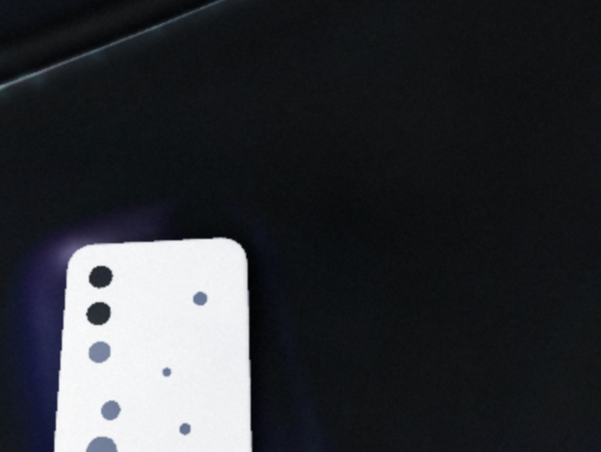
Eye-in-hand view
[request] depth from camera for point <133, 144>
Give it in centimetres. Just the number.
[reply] 39.5
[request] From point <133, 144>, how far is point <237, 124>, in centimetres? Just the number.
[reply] 5.2
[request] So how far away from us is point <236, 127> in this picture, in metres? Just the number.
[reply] 0.398
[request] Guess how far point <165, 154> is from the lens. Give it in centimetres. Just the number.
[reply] 39.2
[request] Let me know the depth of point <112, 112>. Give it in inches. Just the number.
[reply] 15.9
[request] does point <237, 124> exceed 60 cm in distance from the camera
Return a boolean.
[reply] False
